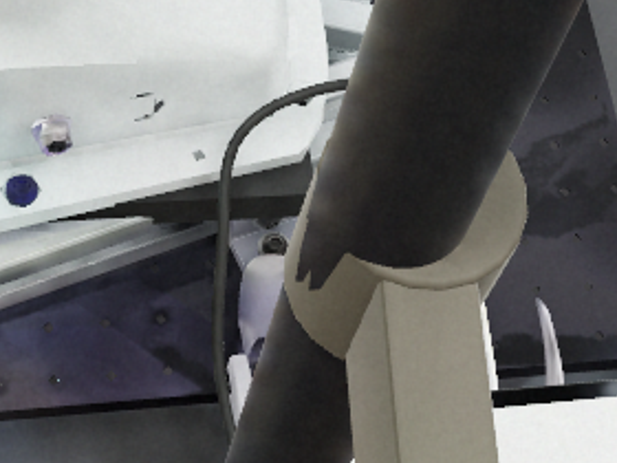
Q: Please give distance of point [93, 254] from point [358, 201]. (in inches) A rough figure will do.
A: approx. 18 inches
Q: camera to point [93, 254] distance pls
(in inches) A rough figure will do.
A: approx. 33 inches
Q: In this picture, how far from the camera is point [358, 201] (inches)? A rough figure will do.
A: approx. 15 inches
